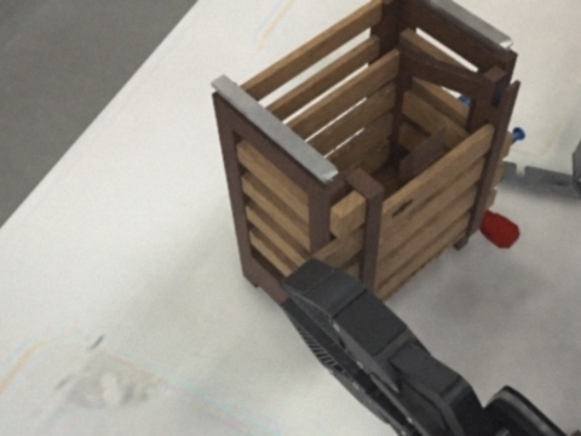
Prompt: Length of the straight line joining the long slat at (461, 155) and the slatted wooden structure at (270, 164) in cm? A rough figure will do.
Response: 12

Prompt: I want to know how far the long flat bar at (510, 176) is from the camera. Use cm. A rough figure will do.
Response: 69

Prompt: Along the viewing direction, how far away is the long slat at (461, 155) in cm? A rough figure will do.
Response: 49

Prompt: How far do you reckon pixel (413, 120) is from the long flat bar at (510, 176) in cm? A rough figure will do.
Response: 16

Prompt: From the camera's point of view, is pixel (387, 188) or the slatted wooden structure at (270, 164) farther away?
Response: pixel (387, 188)

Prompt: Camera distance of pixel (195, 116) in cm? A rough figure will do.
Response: 75

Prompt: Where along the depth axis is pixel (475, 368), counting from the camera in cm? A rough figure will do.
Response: 59

